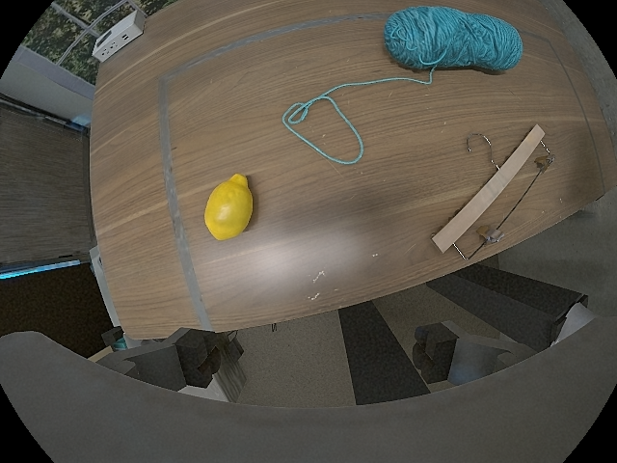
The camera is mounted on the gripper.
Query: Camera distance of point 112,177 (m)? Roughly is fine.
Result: 0.33
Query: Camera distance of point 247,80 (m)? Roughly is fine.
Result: 0.31
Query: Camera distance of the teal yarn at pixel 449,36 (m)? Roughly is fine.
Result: 0.20
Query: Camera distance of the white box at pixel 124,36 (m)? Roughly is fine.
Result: 0.29
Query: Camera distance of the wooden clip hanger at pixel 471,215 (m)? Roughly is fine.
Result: 0.29
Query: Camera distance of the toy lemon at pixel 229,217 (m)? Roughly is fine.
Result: 0.27
